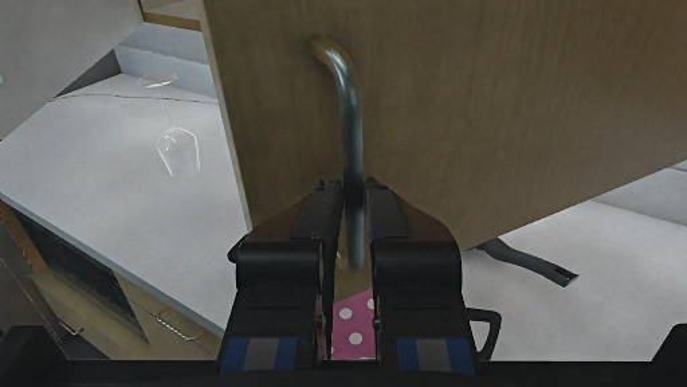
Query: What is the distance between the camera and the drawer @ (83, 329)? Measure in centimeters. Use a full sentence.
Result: The distance between the lens and the drawer @ (83, 329) is 142.6 cm.
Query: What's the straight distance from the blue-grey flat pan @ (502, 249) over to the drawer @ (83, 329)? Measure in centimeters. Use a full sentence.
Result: The distance separating the blue-grey flat pan @ (502, 249) and the drawer @ (83, 329) is roughly 139.7 cm.
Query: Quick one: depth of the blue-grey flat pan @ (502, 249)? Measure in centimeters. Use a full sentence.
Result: The z-distance from the camera to the blue-grey flat pan @ (502, 249) is 67.7 cm.
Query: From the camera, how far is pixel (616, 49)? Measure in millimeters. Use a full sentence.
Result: Pixel (616, 49) lies at roughly 241 mm from the camera.
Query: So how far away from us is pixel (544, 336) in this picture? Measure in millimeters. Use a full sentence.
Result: The z-distance from the camera to pixel (544, 336) is 598 mm.
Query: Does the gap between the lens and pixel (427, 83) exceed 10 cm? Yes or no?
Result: Yes.
